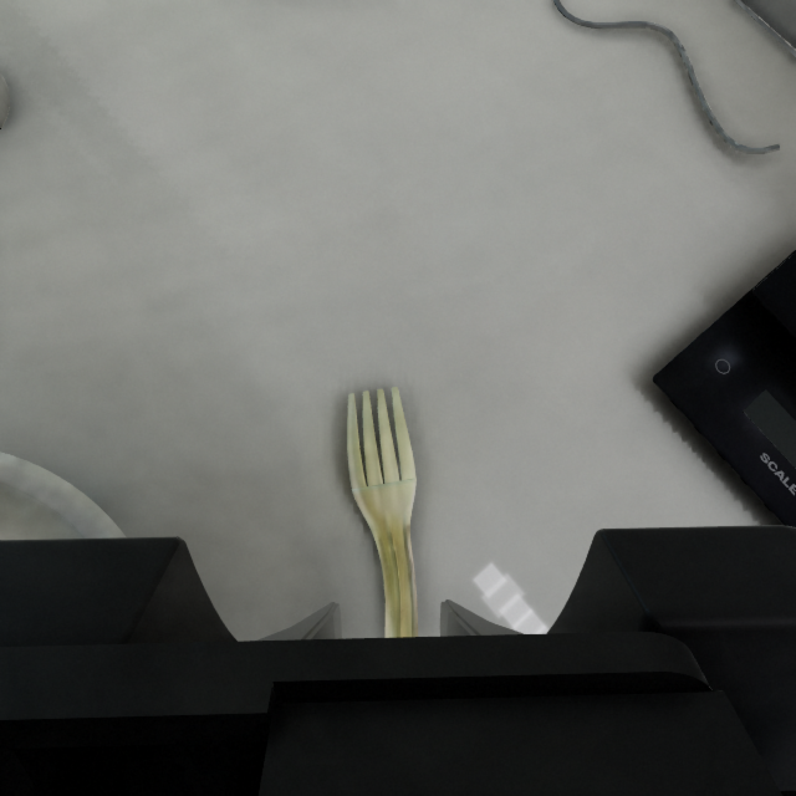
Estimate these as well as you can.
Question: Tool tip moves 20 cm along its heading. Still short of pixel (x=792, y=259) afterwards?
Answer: no

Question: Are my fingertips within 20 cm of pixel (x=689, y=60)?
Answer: no

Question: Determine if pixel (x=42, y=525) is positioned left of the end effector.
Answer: yes

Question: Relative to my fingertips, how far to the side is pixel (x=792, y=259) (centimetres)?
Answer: 16 cm right

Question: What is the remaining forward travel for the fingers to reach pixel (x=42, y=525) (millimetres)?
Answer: approximately 37 mm

